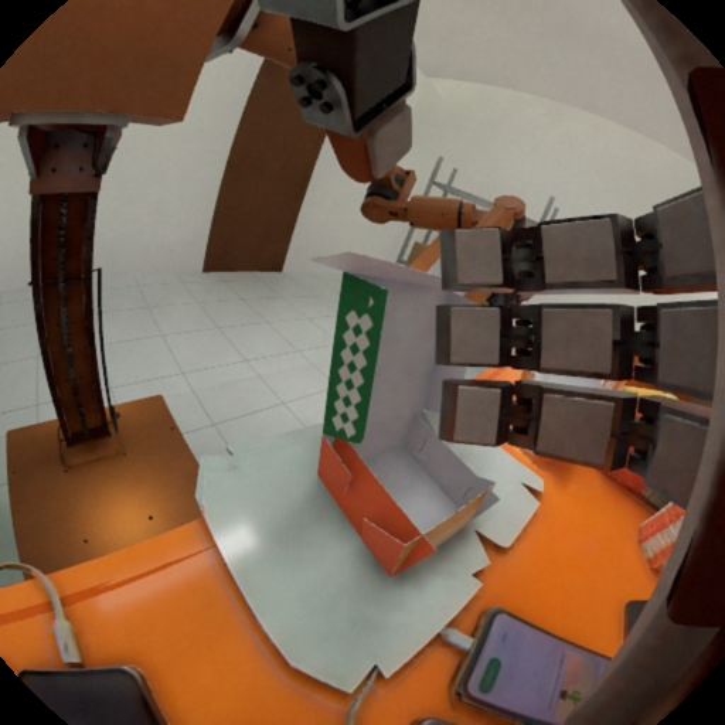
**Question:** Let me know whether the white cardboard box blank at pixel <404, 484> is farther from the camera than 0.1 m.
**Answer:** Yes.

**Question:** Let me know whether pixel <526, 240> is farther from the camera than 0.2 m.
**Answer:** No.

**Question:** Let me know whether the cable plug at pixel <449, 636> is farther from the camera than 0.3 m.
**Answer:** No.

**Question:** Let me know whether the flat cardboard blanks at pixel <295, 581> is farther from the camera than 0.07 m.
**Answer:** Yes.

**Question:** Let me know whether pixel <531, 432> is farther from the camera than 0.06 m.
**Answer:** Yes.

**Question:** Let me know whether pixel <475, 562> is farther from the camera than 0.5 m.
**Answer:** No.

